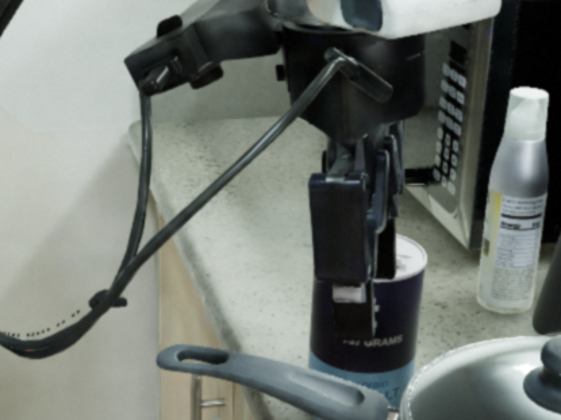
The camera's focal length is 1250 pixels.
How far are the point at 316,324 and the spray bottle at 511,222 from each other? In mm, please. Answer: 260mm
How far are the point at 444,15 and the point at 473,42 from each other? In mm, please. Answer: 607mm
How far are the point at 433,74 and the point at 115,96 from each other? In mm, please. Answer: 505mm
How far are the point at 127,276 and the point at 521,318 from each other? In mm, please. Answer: 673mm
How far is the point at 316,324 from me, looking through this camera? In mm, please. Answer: 954mm
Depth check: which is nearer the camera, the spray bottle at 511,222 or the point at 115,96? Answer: the spray bottle at 511,222
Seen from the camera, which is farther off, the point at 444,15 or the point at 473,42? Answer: the point at 473,42
